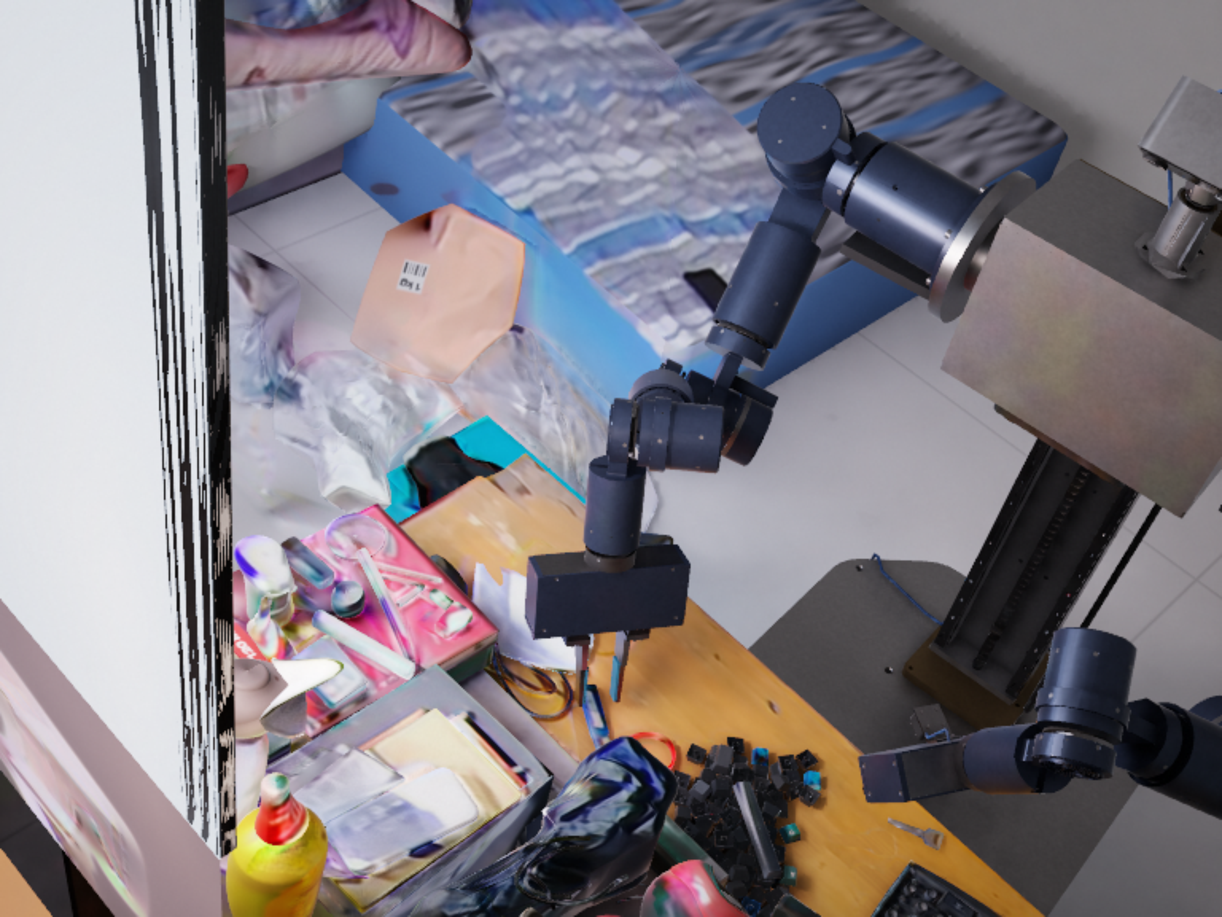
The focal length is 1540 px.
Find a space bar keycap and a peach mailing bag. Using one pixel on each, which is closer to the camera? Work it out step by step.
Space bar keycap: pixel (764, 838), depth ≈ 153.7 cm
Peach mailing bag: pixel (435, 320), depth ≈ 299.3 cm
Comparison: 153.7 < 299.3
Closer: space bar keycap
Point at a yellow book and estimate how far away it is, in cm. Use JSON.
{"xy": [433, 750], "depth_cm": 144.7}
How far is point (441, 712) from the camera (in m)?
1.493
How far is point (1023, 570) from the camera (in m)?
2.045
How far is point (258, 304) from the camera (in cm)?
282.6
